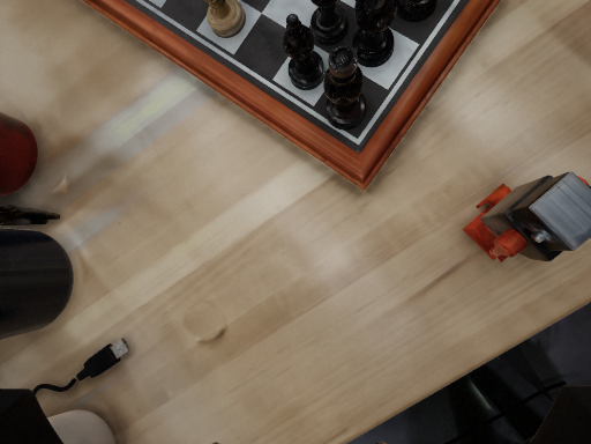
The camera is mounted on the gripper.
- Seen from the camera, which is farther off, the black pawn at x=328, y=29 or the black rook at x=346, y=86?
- the black pawn
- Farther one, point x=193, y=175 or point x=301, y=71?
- point x=193, y=175
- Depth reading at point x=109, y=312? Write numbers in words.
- three hundred twenty millimetres
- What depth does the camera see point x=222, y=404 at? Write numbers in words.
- two hundred ninety-seven millimetres
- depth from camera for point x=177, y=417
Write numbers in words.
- three hundred three millimetres
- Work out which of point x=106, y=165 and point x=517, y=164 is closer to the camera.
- point x=517, y=164
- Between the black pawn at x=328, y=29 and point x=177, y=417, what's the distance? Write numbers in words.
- three hundred twenty-eight millimetres
